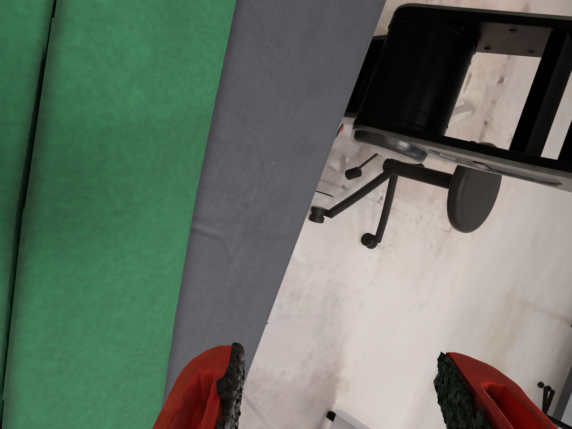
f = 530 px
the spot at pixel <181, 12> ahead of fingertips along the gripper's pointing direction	16.7 centimeters
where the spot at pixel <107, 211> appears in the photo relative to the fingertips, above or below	above
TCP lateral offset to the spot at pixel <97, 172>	left 9.3 centimeters
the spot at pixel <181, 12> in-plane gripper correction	left 6.0 centimeters; up 6.5 centimeters
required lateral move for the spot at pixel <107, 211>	left
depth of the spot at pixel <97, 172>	22.3 centimeters
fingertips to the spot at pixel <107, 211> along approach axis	13.5 centimeters
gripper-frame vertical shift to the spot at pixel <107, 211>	down 1.6 centimeters
